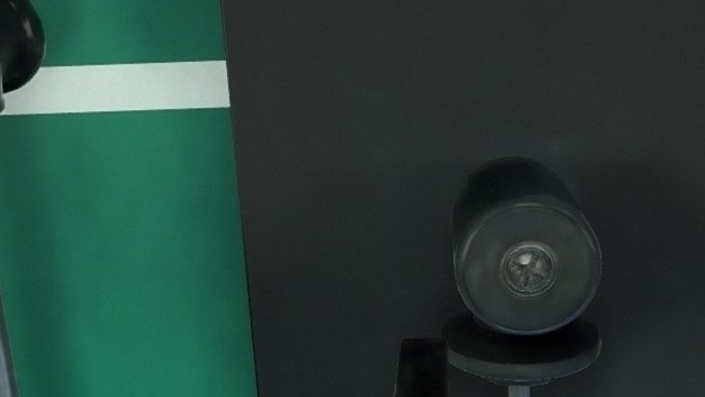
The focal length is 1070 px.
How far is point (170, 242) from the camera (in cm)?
34.6
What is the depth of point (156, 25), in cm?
32.3
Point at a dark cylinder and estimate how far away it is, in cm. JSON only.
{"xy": [521, 267], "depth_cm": 19.2}
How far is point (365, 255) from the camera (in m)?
0.226
